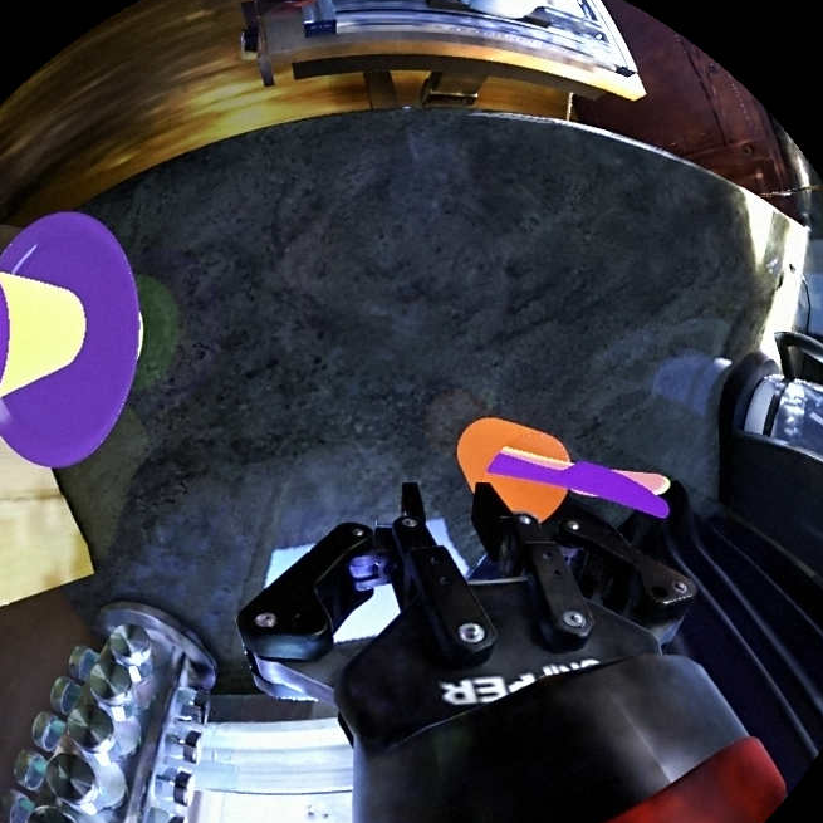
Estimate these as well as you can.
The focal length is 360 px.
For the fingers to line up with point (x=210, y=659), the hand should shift 24.0 cm to the left.
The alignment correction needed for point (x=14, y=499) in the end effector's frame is 36.9 cm to the left and 2.7 cm down.
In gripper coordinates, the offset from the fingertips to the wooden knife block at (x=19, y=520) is 36.5 cm to the left, 4.6 cm down and 3.2 cm forward.
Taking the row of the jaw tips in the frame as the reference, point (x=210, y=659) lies below it.
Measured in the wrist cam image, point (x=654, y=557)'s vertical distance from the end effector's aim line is 17.7 cm down.
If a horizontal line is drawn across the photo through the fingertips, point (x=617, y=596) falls below it.
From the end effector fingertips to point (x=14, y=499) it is 37.1 cm.
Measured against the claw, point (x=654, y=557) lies right.
